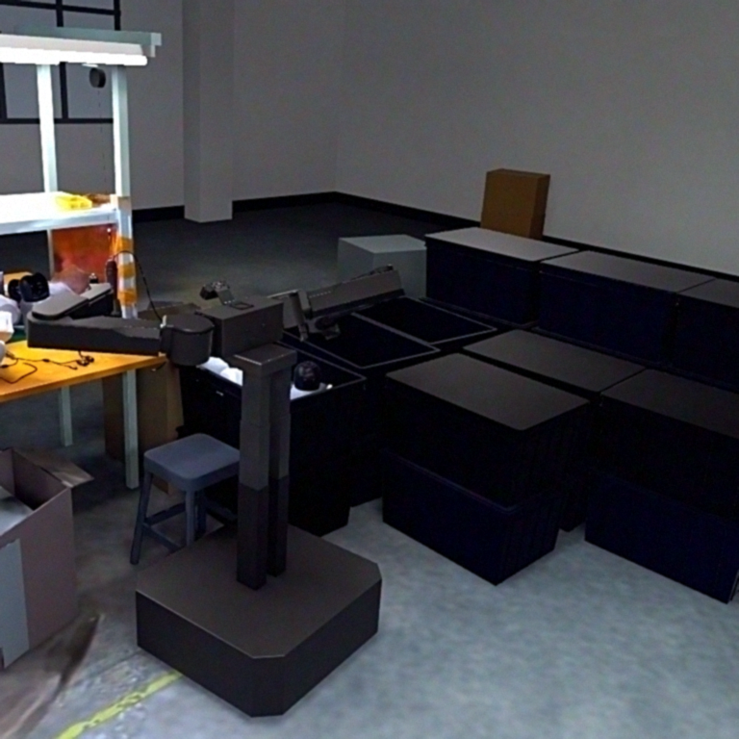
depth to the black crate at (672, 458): 312 cm
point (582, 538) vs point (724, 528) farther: point (582, 538)
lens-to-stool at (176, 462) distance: 290 cm
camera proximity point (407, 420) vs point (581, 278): point (407, 420)
